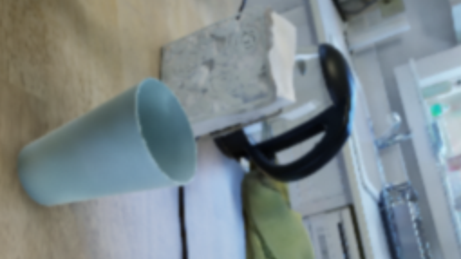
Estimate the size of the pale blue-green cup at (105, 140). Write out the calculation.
Physical size ≈ 14.3 cm
Opposite edges: (18, 154), (191, 127)
Size in pixels = sqrt((191 - 18)^2 + (154 - 127)^2) = 175 px
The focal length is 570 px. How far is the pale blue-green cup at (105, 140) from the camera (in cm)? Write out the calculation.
Distance = focal length * physical size / size in pixels = 570 * 14.3 / 175 = 46.6 cm
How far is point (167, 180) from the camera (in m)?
0.44
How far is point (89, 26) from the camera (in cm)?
63.2
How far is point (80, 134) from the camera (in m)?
0.44
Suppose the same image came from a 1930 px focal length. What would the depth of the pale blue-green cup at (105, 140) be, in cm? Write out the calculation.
Distance = focal length * physical size / size in pixels = 1930 * 14.3 / 175 = 157.7 cm
